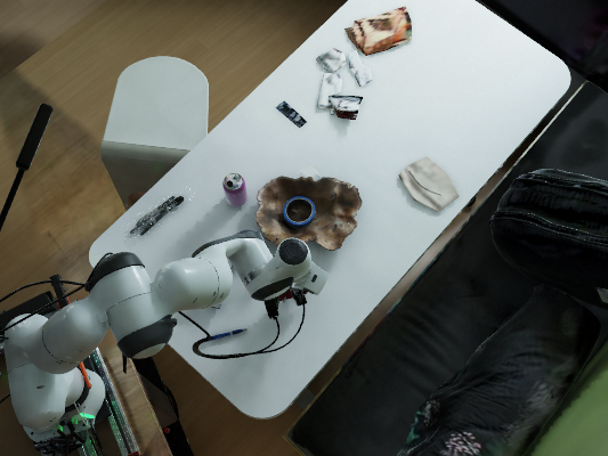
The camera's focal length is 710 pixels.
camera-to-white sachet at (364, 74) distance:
2.3 m
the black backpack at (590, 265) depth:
2.0 m
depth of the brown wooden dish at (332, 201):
2.1 m
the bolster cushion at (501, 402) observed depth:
2.0 m
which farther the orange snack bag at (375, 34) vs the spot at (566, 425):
the orange snack bag at (375, 34)
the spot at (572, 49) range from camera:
2.6 m
